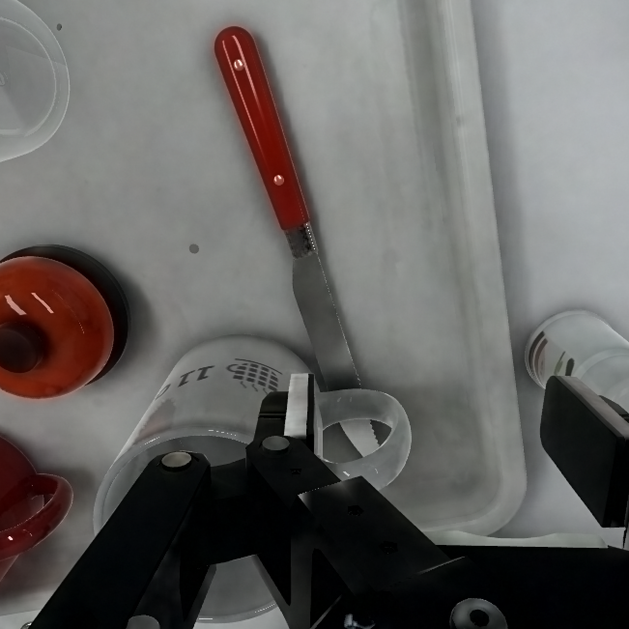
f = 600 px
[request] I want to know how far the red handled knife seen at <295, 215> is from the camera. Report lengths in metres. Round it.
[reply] 0.26 metres or so.
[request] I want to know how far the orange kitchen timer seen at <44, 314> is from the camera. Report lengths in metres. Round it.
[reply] 0.25 metres or so.
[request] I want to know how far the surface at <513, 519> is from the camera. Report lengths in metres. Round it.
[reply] 0.33 metres or so.
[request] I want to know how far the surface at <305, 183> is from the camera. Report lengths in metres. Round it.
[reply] 0.27 metres or so.
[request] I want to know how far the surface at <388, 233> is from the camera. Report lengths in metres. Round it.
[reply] 0.28 metres or so.
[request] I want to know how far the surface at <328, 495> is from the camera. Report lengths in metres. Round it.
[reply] 0.09 metres or so.
